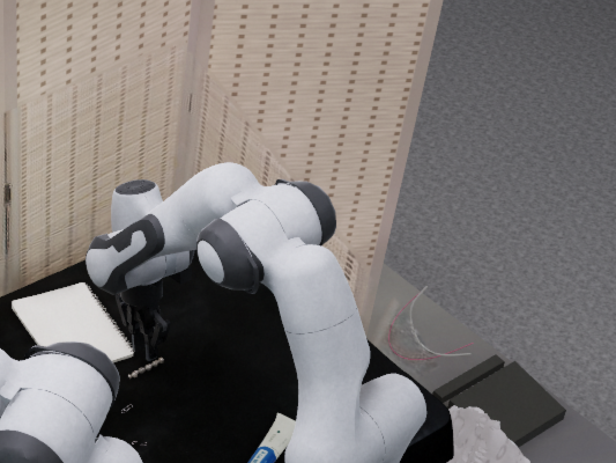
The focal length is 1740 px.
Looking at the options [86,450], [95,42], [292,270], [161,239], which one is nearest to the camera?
[86,450]

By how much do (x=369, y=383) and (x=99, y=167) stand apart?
1094mm

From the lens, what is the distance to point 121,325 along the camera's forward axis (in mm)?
3207

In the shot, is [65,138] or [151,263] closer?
[151,263]

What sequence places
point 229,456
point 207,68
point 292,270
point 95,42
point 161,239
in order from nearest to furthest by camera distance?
point 292,270, point 161,239, point 229,456, point 95,42, point 207,68

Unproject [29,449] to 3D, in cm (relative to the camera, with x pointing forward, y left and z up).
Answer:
(199.2, 32.0, -25.0)

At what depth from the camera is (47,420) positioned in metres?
2.019

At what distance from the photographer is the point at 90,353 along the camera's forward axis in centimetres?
210.0

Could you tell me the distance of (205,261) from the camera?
2.498m

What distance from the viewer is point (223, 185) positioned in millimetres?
2565

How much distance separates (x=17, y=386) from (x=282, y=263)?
0.534 meters

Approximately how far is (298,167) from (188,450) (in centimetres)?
100.5

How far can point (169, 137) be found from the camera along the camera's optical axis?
364.9 centimetres

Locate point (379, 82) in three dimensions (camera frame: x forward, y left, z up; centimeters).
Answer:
(371.9, -15.4, 31.8)

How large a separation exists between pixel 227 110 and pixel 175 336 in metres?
0.662

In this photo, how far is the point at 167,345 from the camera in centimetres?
318.0

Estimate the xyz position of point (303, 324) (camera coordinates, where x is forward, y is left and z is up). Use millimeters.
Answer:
(2470, 7, -132)

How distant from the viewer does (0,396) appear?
6.738ft

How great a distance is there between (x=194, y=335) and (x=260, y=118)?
673 mm

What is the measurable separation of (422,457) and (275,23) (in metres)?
0.994

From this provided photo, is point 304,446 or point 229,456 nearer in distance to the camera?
point 304,446

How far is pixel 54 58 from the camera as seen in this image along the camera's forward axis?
10.579 ft

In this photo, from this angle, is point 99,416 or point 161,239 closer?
point 99,416
